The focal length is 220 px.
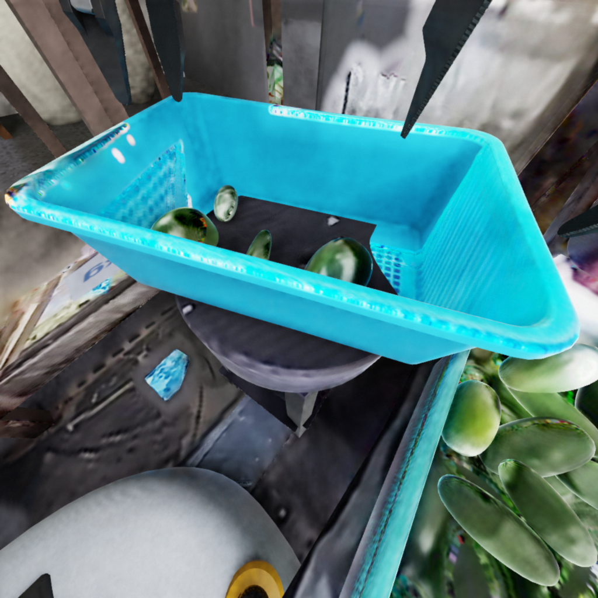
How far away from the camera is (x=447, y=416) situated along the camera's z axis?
0.173 metres

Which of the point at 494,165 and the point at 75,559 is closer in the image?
the point at 494,165

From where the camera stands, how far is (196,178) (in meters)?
0.311

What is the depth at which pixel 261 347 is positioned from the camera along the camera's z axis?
20.8cm

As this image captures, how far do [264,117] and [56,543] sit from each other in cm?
59.2

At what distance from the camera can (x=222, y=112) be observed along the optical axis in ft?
0.887

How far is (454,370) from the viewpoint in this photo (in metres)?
0.193

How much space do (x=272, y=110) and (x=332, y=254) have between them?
19.4 cm

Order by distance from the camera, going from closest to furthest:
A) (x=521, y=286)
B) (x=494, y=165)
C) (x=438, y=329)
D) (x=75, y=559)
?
(x=438, y=329), (x=521, y=286), (x=494, y=165), (x=75, y=559)

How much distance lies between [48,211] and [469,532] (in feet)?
1.082

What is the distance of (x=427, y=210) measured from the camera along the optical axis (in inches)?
11.02

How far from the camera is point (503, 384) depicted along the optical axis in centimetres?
22.7

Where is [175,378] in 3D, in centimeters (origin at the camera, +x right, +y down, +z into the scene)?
(-34.9, 22.5, 62.4)

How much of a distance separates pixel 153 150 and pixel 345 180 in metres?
0.224

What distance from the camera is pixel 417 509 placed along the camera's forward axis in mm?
174

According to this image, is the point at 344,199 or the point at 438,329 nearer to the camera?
the point at 438,329

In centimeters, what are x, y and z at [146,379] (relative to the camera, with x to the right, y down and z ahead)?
(-43.0, 22.6, 62.3)
